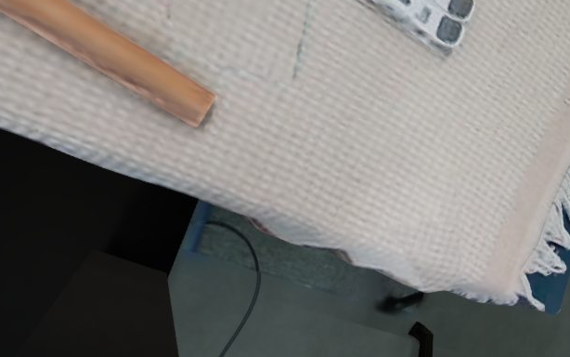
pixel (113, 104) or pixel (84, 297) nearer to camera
pixel (113, 104)
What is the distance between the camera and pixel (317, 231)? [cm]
36.2 cm
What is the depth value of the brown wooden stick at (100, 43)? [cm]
26.8 cm
